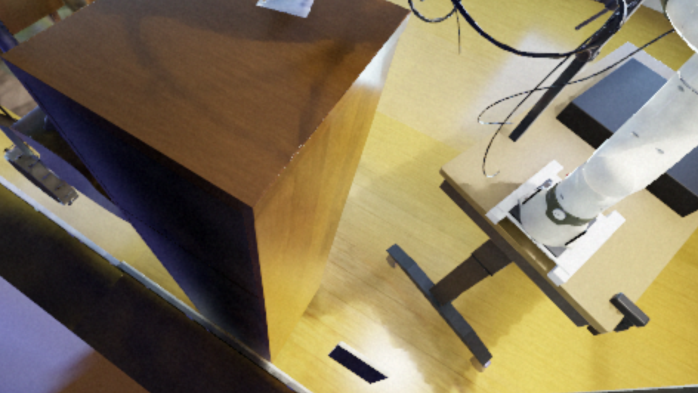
From the viewpoint, pixel (110,217) is farther than the wooden cabinet located at (269,144) by approximately one hundred forty-one centimetres.
The distance between the lens and pixel (64,39) is forty-three centimetres.
The depth of pixel (351,257) is one hundred ninety-five centimetres.
The distance from the camera to pixel (139,87) is forty-two centimetres.
